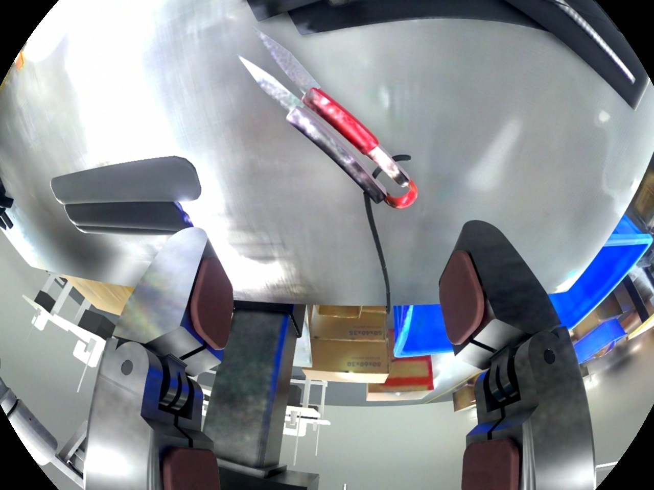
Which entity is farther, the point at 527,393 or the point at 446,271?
the point at 446,271

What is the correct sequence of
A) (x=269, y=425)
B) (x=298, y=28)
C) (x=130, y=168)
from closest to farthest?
(x=298, y=28)
(x=130, y=168)
(x=269, y=425)

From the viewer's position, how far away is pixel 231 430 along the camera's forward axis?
0.321 m

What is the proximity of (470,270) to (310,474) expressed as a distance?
0.525m

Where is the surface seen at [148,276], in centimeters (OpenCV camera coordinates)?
(-6.5, 1.2, 7.5)

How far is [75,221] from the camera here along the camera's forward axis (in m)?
0.180

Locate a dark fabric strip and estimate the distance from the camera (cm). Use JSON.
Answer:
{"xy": [93, 182], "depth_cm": 14.6}

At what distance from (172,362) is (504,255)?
12.3 cm

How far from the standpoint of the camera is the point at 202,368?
8.0 centimetres

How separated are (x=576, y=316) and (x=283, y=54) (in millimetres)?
849

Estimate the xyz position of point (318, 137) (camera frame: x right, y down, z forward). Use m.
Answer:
(-0.004, -0.052, 0.114)

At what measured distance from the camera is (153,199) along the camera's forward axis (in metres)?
0.156

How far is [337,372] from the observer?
1.472 meters

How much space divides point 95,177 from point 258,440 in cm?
42.0

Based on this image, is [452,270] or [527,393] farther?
[452,270]

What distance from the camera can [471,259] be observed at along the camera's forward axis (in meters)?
0.077

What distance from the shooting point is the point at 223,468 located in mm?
259

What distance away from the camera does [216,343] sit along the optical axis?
0.079m
